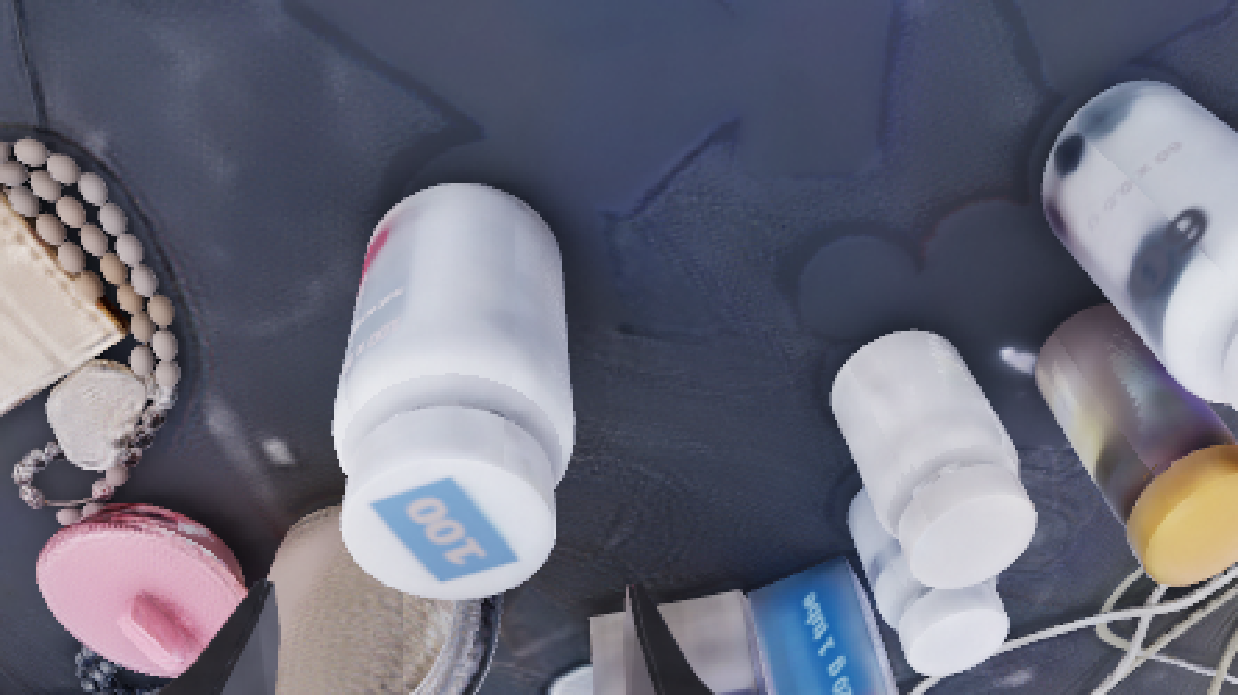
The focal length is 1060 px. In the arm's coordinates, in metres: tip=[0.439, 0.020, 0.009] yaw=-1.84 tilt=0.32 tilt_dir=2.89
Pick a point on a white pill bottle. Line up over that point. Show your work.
White pill bottle: at (1169, 173)
Where the gripper would land: (454, 522)
Gap right in the picture ≈ 0.163 m
Gap up in the picture ≈ 0.049 m
Picture right, in the arm's axes = (cos(yaw), sin(yaw)) = (cos(-1.84), sin(-1.84)) = (-0.266, -0.964)
Picture up, in the arm's axes = (-sin(yaw), cos(yaw)) = (0.964, -0.266)
Move = gap right · picture right + gap up · picture up = 0.163 · (-0.266, -0.964) + 0.049 · (0.964, -0.266) = (0.004, -0.170) m
Goal = tip + move = (0.439, 0.020) + (0.004, -0.170) = (0.443, -0.150) m
Distance to move = √(0.004² + (-0.170)²) = 0.170 m
Lined up before moving (within 0.02 m)? 0.170 ≥ 0.02, so no
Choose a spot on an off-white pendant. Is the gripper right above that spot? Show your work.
Off-white pendant: at (90, 429)
Where the gripper would land: (454, 522)
Gap right in the picture ≈ -0.114 m
Gap up in the picture ≈ -0.054 m (as if seen from straight overhead; perspective puts the point's pixel above the landing spot)
Picture right, in the arm's axes = (cos(yaw), sin(yaw)) = (cos(-1.84), sin(-1.84)) = (-0.266, -0.964)
Picture up, in the arm's axes = (-sin(yaw), cos(yaw)) = (0.964, -0.266)
Move = gap right · picture right + gap up · picture up = -0.114 · (-0.266, -0.964) + (-0.054) · (0.964, -0.266) = (-0.022, 0.124) m
Goal = tip + move = (0.439, 0.020) + (-0.022, 0.124) = (0.417, 0.144) m
Distance to move = √((-0.022)² + 0.124²) = 0.126 m
Lined up (within 0.02 m)? 0.126 ≥ 0.02, so no
